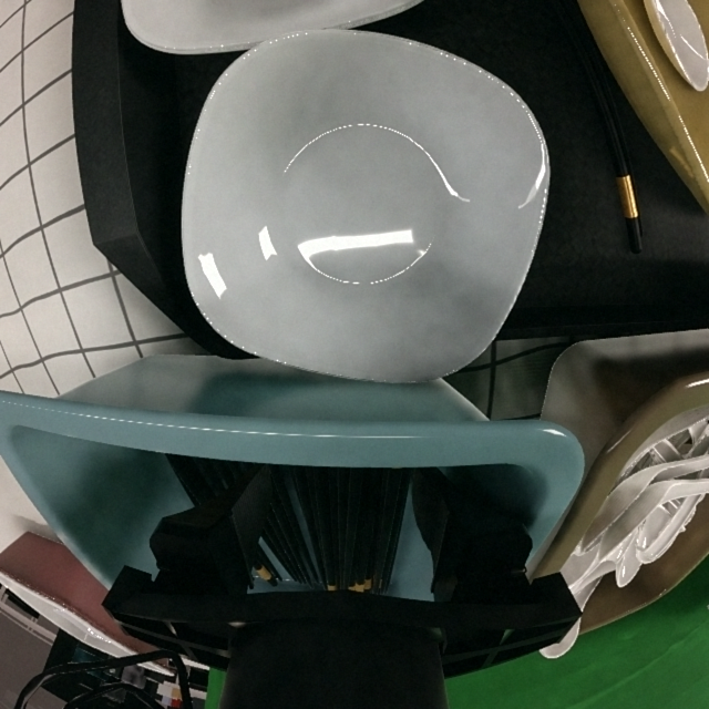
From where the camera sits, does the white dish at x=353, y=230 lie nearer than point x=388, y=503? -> Yes.
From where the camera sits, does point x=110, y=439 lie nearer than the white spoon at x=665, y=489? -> Yes.
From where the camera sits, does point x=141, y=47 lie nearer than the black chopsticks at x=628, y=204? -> Yes.
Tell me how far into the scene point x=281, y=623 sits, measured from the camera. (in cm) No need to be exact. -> 6 centimetres.
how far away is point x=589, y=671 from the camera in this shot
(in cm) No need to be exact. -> 18 centimetres.
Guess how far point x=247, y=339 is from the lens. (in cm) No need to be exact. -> 13 centimetres.
